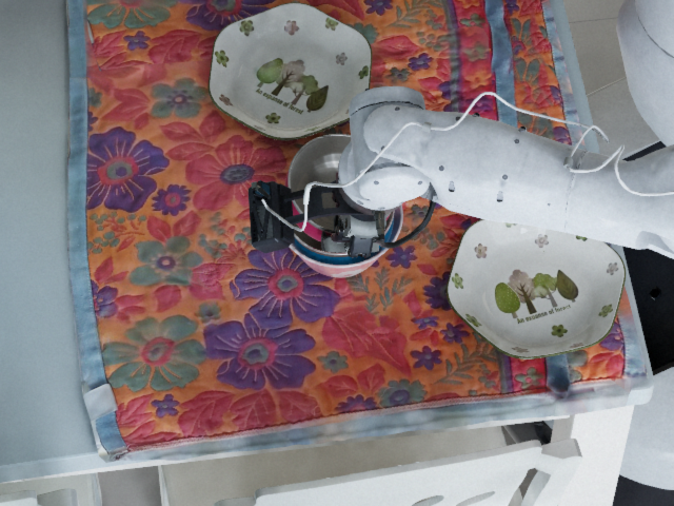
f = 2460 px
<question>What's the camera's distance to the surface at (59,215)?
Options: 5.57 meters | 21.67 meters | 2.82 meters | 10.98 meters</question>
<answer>2.82 meters</answer>
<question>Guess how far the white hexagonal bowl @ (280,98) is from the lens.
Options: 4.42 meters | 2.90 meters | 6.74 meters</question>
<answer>2.90 meters</answer>
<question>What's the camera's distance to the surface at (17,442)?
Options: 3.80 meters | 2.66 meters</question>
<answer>2.66 meters</answer>
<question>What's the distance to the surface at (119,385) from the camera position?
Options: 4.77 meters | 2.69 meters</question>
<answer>2.69 meters</answer>
